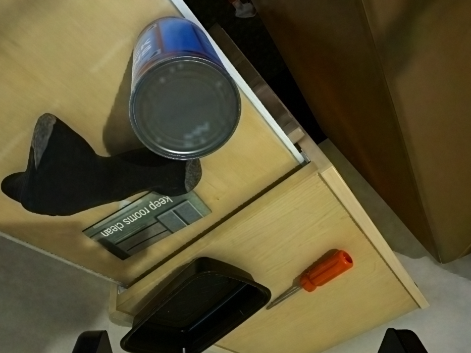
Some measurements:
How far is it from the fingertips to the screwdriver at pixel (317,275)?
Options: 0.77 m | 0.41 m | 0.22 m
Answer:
0.41 m
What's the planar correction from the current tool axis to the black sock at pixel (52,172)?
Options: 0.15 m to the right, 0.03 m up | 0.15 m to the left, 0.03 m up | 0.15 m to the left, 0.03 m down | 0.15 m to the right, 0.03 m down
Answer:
0.15 m to the left, 0.03 m down
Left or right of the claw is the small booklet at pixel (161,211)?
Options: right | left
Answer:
left
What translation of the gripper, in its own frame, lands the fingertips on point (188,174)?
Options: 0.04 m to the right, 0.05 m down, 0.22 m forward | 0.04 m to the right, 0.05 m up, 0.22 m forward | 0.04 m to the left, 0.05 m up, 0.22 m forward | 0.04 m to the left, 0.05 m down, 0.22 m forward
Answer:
0.04 m to the left, 0.05 m down, 0.22 m forward
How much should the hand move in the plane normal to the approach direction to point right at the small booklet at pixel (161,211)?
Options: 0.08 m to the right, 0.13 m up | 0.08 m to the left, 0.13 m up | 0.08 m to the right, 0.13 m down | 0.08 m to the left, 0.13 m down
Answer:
0.08 m to the left, 0.13 m down
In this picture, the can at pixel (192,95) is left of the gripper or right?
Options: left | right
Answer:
left
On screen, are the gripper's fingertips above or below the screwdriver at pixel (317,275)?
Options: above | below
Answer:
below
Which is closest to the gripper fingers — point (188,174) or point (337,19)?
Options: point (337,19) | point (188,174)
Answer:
point (188,174)
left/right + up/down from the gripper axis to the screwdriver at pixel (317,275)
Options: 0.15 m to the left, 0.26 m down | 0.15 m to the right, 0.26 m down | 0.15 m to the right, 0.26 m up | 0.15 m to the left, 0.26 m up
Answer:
0.15 m to the right, 0.26 m down
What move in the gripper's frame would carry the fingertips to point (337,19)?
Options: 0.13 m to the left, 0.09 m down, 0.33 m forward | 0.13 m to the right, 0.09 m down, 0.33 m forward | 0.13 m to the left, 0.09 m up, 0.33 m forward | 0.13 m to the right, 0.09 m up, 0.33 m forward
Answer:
0.13 m to the right, 0.09 m up, 0.33 m forward
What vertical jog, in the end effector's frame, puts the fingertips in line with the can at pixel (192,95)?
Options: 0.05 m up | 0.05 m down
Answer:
0.05 m up
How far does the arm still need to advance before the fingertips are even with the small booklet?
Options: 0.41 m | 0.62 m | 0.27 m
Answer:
0.27 m
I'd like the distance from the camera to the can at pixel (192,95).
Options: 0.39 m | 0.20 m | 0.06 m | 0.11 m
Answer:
0.20 m
